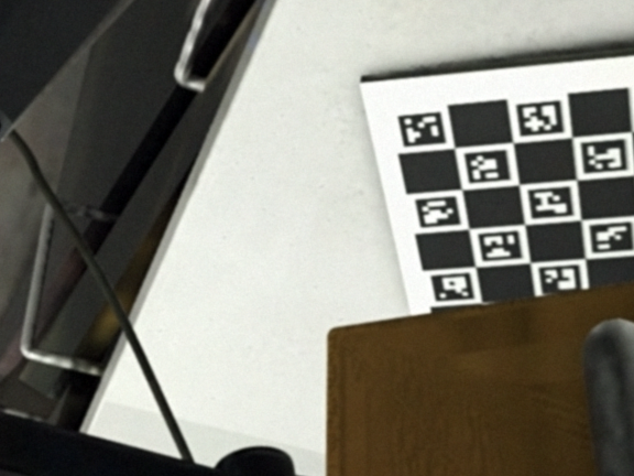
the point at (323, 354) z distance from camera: 1.002m
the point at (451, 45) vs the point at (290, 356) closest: the point at (451, 45)
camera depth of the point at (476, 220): 0.908m
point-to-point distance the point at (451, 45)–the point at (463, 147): 0.060m
